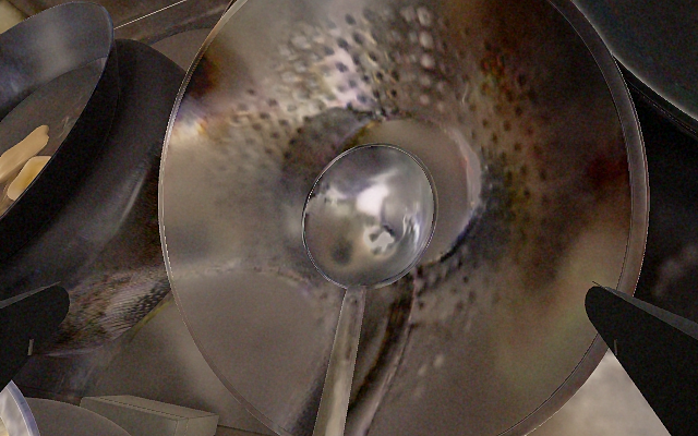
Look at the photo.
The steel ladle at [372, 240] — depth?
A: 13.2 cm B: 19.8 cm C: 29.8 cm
C

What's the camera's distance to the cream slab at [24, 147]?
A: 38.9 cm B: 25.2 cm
A

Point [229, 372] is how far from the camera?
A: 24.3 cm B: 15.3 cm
A

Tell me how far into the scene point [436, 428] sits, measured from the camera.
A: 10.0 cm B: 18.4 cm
B

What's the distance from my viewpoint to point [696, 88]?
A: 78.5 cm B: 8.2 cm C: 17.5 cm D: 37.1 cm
C

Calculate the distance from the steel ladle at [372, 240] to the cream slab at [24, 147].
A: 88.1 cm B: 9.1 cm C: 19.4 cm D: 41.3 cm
D

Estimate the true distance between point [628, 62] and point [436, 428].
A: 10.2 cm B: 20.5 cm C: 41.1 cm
B

